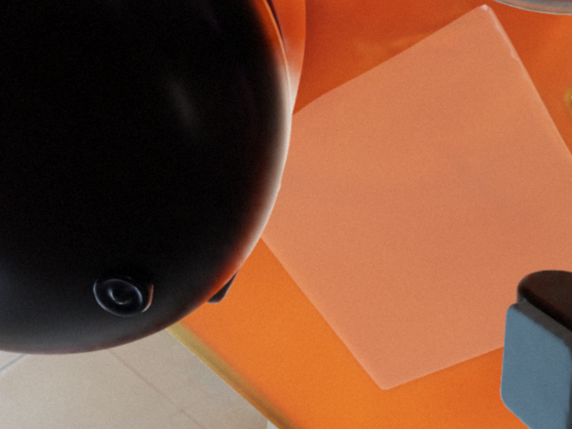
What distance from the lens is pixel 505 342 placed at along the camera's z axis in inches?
5.11

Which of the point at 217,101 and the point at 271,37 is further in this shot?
the point at 271,37

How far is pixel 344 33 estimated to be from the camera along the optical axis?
1.690ft

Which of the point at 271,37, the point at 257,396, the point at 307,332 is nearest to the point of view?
the point at 271,37

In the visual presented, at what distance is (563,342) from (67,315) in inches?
10.63

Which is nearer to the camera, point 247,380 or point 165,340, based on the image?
point 247,380

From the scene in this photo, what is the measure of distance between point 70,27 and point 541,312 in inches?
8.13

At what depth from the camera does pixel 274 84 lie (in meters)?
0.321

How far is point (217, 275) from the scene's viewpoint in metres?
0.350

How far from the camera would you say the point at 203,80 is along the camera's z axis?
0.289 meters

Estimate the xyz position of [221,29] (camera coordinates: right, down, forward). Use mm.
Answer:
(-26, -75, 293)

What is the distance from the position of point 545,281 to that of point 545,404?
23mm

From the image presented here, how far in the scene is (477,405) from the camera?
707 millimetres

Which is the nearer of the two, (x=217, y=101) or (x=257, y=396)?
(x=217, y=101)

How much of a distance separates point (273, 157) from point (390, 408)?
1.503 feet

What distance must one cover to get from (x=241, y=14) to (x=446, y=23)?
24.6 centimetres

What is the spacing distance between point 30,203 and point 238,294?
375 mm

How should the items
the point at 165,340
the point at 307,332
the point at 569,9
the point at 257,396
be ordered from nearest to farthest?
1. the point at 569,9
2. the point at 307,332
3. the point at 257,396
4. the point at 165,340

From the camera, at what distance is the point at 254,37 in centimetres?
30.8

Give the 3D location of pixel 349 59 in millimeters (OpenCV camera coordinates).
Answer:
(46, -113, 525)

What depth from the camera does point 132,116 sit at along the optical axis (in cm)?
28.2

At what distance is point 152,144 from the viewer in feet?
0.946

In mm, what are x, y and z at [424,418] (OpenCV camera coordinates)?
(138, 204, 724)
